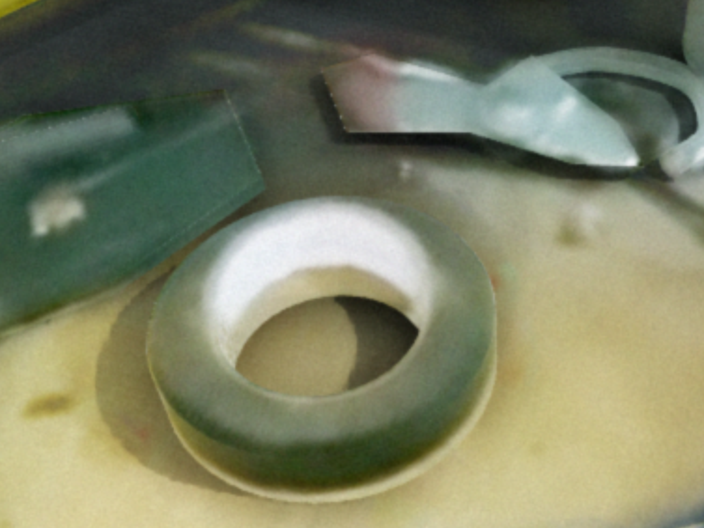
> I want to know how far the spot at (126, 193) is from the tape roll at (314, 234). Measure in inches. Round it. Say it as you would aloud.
two inches
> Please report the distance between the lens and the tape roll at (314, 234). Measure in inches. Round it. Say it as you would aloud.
ten inches
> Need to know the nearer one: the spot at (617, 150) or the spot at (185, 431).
the spot at (185, 431)
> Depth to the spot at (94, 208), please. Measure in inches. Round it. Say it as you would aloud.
eleven inches
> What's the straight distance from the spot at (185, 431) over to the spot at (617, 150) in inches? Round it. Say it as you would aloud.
five inches
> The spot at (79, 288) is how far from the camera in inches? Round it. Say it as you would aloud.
ten inches
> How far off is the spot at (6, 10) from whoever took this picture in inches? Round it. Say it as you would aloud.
eleven inches
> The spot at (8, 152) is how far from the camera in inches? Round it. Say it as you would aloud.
eleven inches
